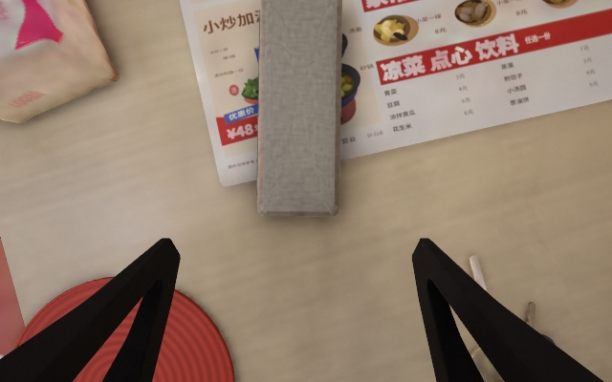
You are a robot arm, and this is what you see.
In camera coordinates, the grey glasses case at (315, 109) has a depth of 0.184 meters.
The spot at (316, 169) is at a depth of 0.184 meters.
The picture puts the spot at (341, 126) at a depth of 0.211 meters.
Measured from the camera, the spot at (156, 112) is 0.212 meters away.
